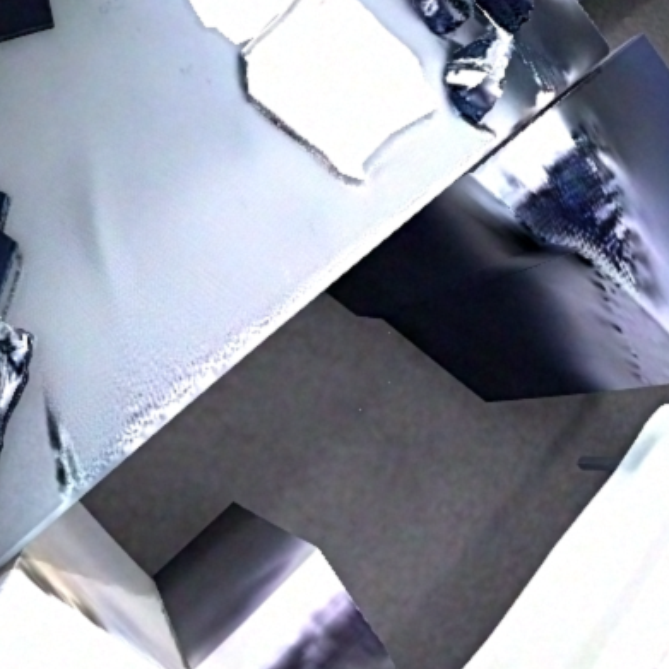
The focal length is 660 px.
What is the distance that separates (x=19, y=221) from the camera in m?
0.63

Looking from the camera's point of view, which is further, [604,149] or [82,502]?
[82,502]

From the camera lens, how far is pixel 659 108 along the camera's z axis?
1068mm

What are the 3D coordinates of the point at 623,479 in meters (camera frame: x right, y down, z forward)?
(0.530, 0.289, 1.134)

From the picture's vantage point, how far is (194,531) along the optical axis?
4.696ft

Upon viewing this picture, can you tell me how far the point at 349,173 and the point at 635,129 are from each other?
606 millimetres

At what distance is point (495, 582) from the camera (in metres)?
1.67

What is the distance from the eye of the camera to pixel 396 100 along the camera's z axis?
0.80 metres

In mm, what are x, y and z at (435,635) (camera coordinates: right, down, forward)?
(232, 796, 1593)

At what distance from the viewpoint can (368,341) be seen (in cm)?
163.9

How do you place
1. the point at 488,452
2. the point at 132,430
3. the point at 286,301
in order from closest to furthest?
the point at 132,430 → the point at 286,301 → the point at 488,452

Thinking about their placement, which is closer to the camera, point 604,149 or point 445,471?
point 604,149

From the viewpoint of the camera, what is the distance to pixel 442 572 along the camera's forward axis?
1625 mm

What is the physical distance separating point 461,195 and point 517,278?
24.8 cm

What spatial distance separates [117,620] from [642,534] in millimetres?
853

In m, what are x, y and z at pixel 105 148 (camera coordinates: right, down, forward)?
(-0.256, -0.193, 0.671)

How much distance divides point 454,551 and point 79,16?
1.48 metres

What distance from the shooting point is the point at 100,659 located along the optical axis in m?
0.56

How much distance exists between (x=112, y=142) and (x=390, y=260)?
0.69 meters

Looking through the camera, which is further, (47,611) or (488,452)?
(488,452)

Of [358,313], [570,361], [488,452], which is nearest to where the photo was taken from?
[570,361]

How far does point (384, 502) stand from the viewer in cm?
159.7

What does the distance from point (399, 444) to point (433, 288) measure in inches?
20.28
